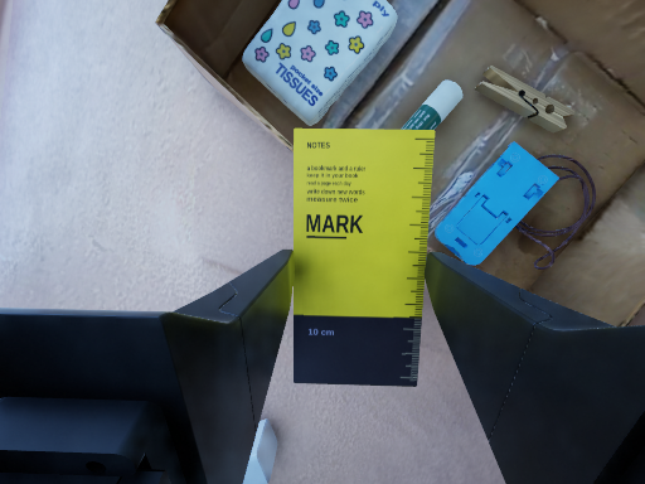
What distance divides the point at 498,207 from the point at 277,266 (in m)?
0.166

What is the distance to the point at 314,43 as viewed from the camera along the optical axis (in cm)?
16.8

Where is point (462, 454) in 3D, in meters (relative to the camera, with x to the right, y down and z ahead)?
(0.107, 0.162, 0.227)

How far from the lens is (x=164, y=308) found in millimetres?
218

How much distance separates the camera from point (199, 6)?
14.4cm

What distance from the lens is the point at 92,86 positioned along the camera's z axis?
0.202 m

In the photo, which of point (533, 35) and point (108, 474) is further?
point (533, 35)

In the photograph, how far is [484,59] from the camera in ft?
0.634

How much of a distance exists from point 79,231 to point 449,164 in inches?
10.39

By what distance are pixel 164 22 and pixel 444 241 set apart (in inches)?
7.47

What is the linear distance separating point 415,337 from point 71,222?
24.2 cm

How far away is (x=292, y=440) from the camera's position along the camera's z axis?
228 millimetres

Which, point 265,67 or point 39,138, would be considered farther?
point 39,138

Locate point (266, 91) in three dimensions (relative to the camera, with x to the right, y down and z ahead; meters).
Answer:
(-0.037, -0.100, 0.198)

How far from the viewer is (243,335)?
0.062 meters

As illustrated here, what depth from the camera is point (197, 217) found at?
0.691ft
